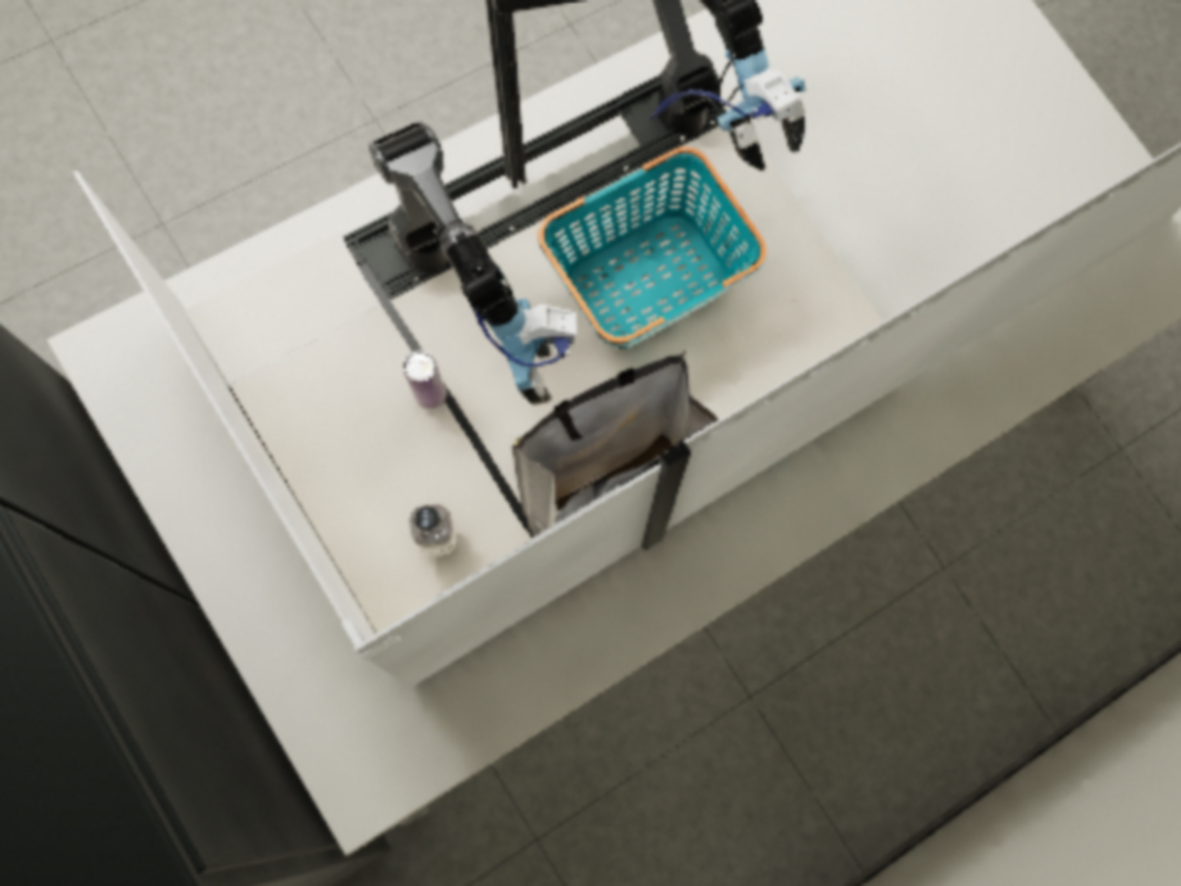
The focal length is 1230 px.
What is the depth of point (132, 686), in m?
1.559
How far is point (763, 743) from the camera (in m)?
2.961
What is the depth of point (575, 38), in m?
3.380
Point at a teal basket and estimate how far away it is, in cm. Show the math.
Location: (724, 275)
Endpoints: (569, 293), (734, 198)
Apparent span = sqrt((734 - 569)^2 + (293 - 198)^2) = 190 px
Physical span: about 34.7 cm
Depth = focal length * physical span / apparent span = 1230 * 34.7 / 190 = 224.6 cm
